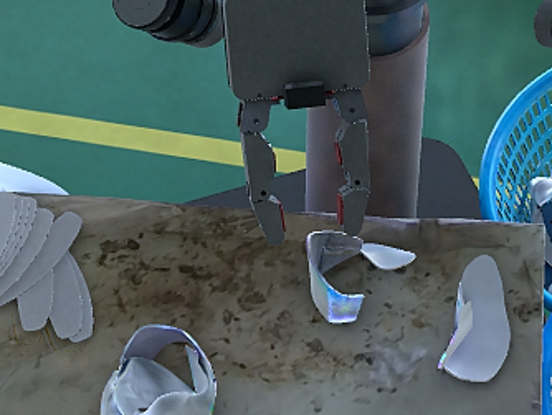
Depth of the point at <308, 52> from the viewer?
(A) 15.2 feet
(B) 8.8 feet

(B) 8.8 feet

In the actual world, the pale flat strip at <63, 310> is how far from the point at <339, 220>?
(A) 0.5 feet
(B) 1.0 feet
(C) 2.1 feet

(B) 1.0 feet

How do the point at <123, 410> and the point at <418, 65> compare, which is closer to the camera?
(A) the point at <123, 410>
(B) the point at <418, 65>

(A) the point at <123, 410>

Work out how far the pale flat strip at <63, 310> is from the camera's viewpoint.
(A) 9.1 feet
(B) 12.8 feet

(A) 9.1 feet

